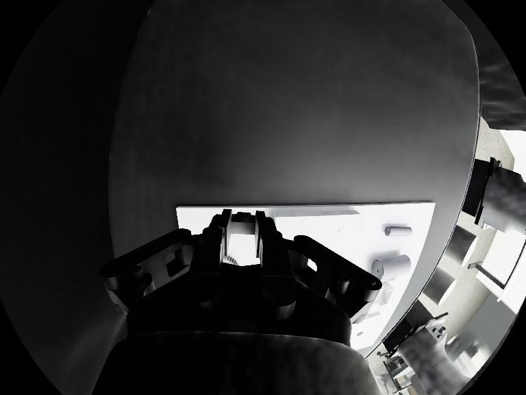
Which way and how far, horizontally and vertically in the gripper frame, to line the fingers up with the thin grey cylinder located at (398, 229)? Right: 21.0 cm, down: 4.3 cm.
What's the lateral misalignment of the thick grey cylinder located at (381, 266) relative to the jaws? Right: 18.4 cm.
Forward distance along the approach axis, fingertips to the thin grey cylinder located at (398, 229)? 4.5 cm.
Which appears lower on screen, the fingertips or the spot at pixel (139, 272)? The spot at pixel (139, 272).
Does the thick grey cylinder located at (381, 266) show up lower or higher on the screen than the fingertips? Lower.
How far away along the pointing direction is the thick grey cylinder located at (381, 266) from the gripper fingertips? 3.4 cm.
